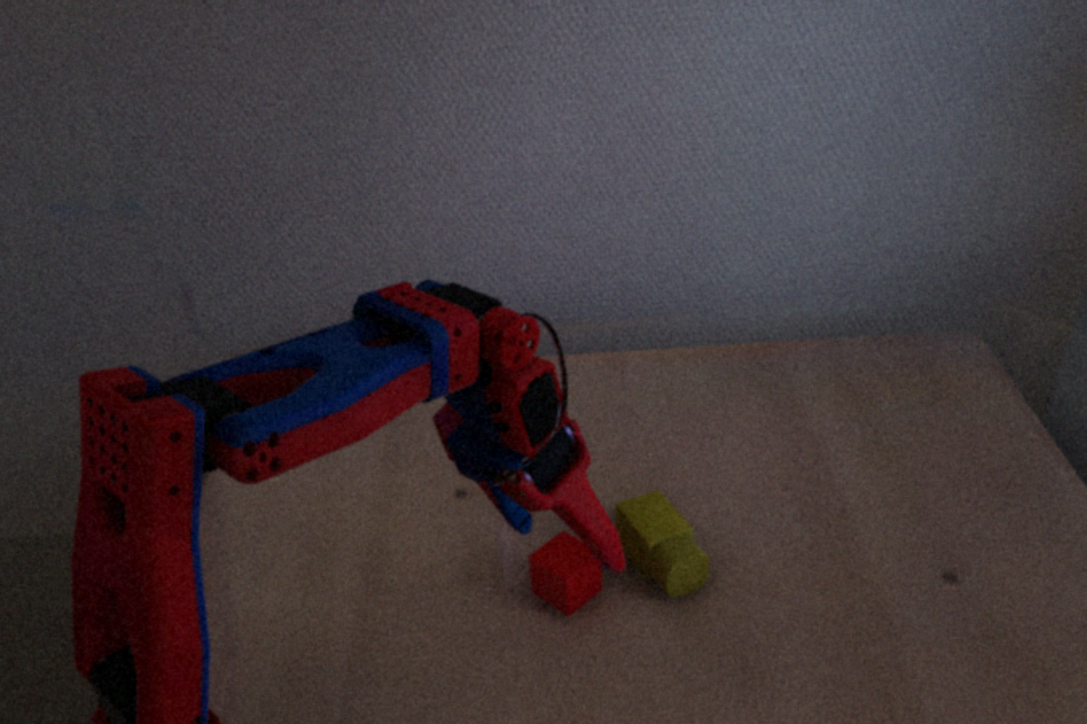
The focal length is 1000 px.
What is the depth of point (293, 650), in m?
0.588
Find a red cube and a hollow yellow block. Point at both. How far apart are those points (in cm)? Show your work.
Red cube: at (563, 576), depth ≈ 57.2 cm
Hollow yellow block: at (664, 544), depth ≈ 58.5 cm
Gap across the image ≈ 6.3 cm
Depth gap = 58.5 - 57.2 = 1.3 cm
Straight-line distance = √(gap across the image² + depth gap²) = √(6.3² + 1.3²) = 6.4 cm
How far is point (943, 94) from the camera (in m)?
0.737
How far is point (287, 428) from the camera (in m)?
0.360
